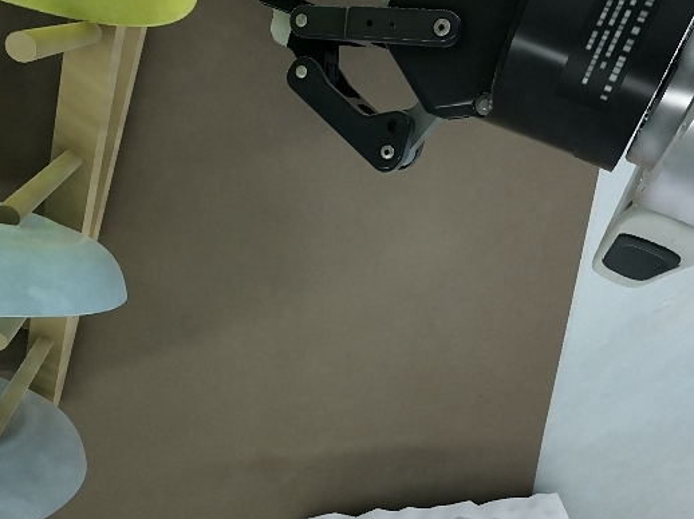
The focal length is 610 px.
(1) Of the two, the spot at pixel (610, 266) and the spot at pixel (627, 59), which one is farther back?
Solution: The spot at pixel (610, 266)
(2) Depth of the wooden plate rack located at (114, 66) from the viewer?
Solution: 25.2 centimetres
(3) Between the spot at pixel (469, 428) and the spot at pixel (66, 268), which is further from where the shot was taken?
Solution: The spot at pixel (469, 428)
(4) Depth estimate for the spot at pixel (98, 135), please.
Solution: 26.1 centimetres
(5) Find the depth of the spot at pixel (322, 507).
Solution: 45.0 centimetres
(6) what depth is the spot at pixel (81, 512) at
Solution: 42.2 centimetres
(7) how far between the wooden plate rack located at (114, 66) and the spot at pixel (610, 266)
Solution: 21.9 centimetres
